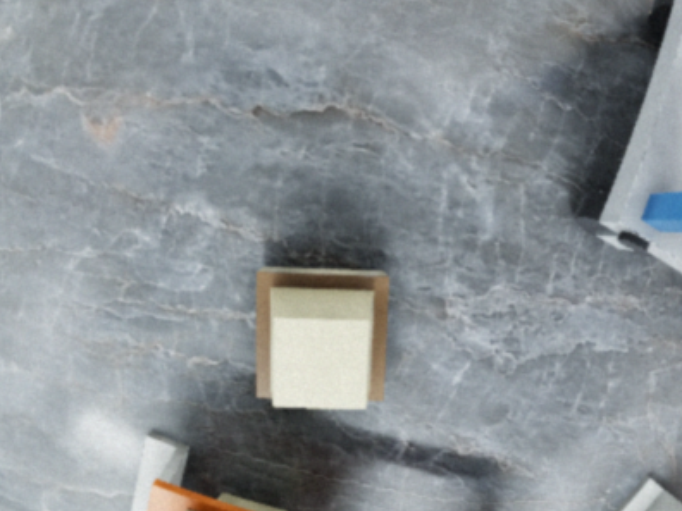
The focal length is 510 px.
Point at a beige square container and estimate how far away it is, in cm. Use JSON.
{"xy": [334, 346], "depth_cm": 15.6}
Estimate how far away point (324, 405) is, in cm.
15.6
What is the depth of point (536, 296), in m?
0.217
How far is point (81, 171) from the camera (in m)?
0.200
